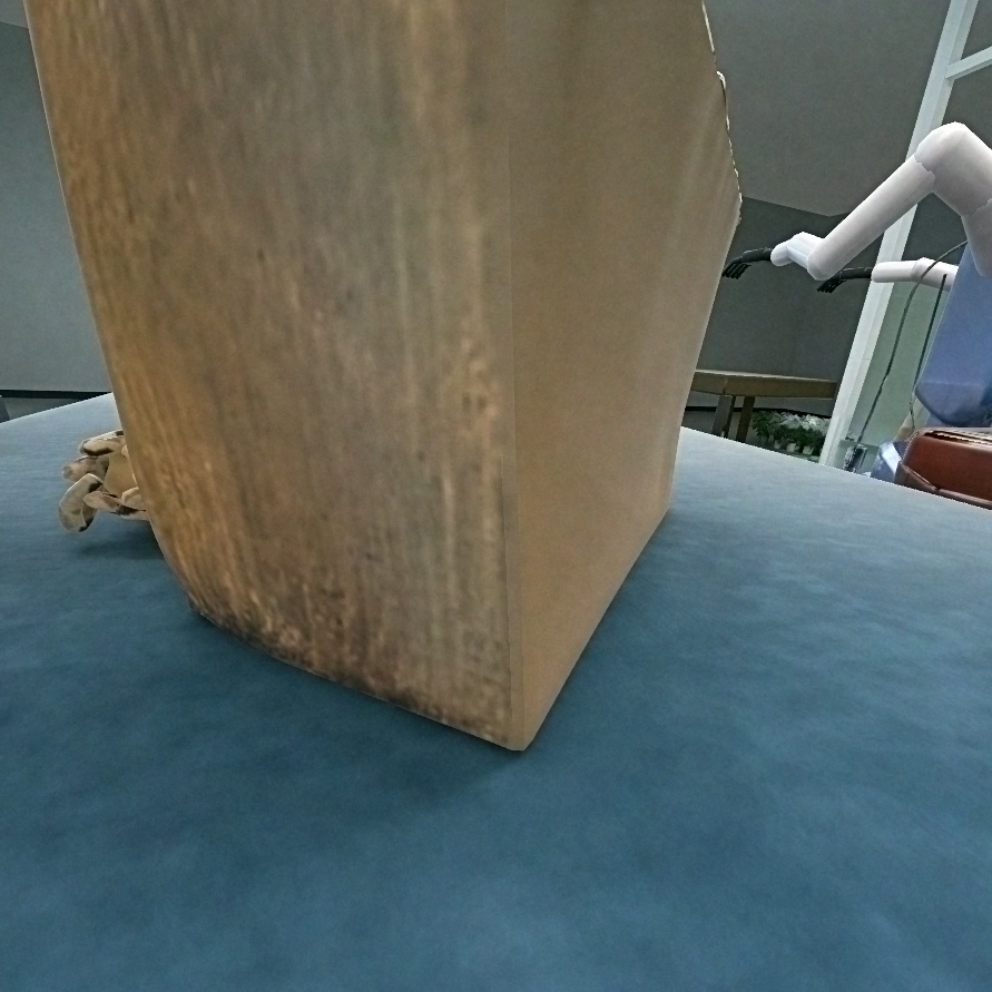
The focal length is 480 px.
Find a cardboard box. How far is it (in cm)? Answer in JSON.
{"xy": [511, 173], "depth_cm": 7.0}
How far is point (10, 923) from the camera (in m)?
0.076
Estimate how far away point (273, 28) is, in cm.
7.6
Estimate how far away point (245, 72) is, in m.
0.082
